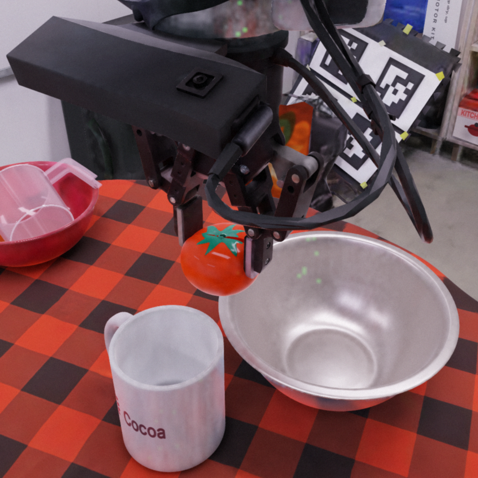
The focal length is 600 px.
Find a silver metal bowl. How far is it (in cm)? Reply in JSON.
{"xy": [387, 310], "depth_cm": 56.9}
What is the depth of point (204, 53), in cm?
28.6
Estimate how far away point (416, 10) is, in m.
2.184
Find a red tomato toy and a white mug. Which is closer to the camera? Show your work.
Red tomato toy: at (203, 259), depth ≈ 41.7 cm
White mug: at (162, 374), depth ≈ 50.3 cm
Comparison: 41.7 < 50.3
Closer: red tomato toy
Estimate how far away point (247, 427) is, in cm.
48.8
